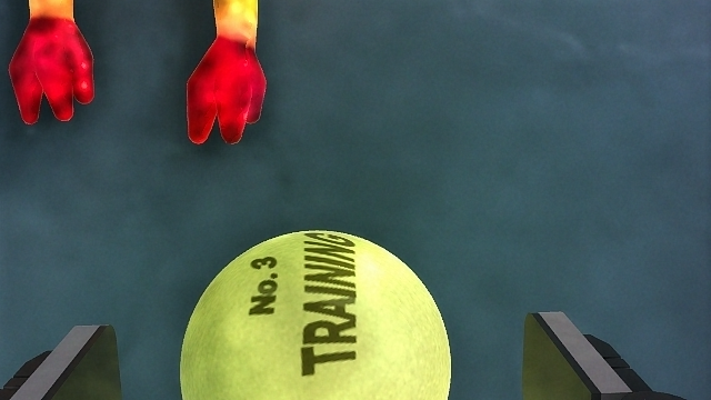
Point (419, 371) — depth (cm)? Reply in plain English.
Point (419, 371) sits 15.1 cm from the camera.
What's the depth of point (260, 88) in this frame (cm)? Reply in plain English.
The camera depth at point (260, 88) is 19.8 cm.
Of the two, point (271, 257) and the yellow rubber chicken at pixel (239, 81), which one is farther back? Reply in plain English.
Of point (271, 257) and the yellow rubber chicken at pixel (239, 81), the one farther from the camera is the yellow rubber chicken at pixel (239, 81).
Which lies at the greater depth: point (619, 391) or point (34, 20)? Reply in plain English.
Of point (619, 391) and point (34, 20), the one with the larger depth is point (34, 20).
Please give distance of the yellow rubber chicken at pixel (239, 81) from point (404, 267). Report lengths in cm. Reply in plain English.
Taking depth into account, the yellow rubber chicken at pixel (239, 81) and point (404, 267) are 7.0 cm apart.
